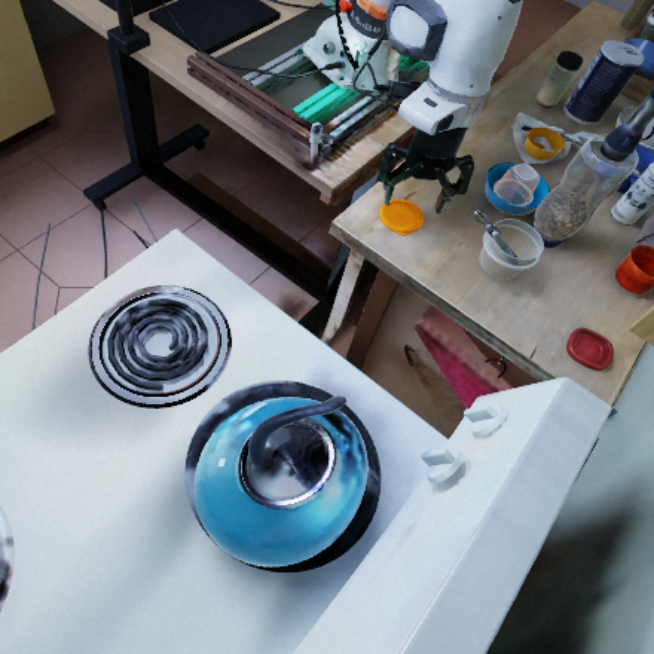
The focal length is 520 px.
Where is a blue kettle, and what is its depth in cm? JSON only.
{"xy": [257, 494], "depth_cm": 54.3}
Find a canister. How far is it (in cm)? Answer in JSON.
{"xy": [610, 64], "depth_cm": 102.6}
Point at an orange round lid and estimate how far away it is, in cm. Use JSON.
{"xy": [391, 217], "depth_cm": 92.5}
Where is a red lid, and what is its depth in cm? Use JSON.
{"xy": [593, 354], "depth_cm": 81.2}
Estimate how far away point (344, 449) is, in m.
0.578
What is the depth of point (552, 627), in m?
0.542
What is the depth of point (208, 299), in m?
0.796
